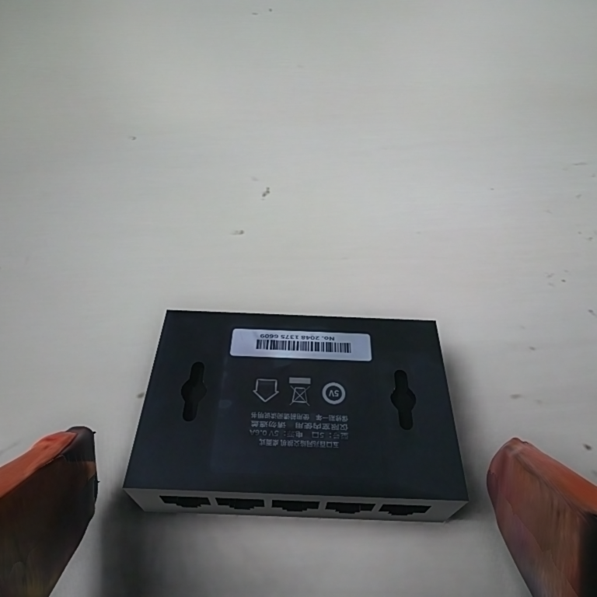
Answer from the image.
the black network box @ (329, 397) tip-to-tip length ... 3.2 inches
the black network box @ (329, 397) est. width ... 2.2 inches
